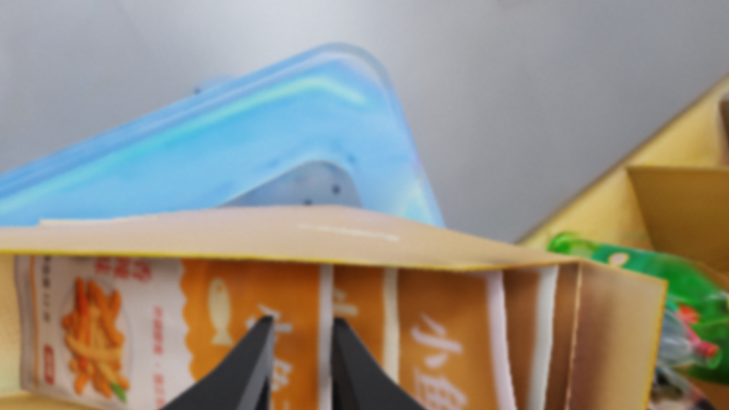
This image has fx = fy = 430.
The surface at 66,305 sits 13 cm from the camera.
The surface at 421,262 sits 9 cm from the camera.
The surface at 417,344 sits 11 cm from the camera.
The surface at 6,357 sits 14 cm from the camera.
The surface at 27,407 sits 14 cm from the camera.
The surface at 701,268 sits 69 cm from the camera.
